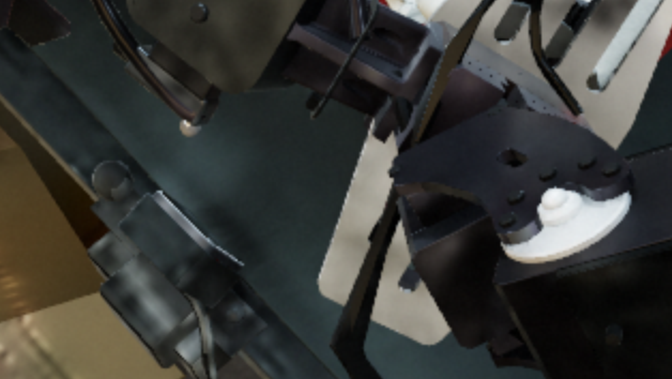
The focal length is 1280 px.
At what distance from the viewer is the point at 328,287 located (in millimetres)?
387

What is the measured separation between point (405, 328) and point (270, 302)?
0.211 m

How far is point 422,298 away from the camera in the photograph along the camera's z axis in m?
0.390

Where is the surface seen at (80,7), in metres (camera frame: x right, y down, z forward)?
(-0.140, -0.100, 0.693)

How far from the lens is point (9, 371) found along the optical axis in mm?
1412

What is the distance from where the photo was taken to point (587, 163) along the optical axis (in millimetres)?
258

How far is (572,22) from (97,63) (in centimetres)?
35.1

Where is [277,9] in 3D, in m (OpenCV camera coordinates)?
(-0.015, -0.045, 0.320)

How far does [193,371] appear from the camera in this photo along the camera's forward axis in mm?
599

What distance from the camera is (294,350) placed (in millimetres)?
587

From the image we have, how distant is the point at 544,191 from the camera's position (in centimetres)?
26.0

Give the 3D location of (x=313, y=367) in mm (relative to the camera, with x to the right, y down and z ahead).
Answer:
(-10, 80, 583)

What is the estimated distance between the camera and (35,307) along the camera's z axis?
1.434 meters

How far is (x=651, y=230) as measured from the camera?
23.8 cm
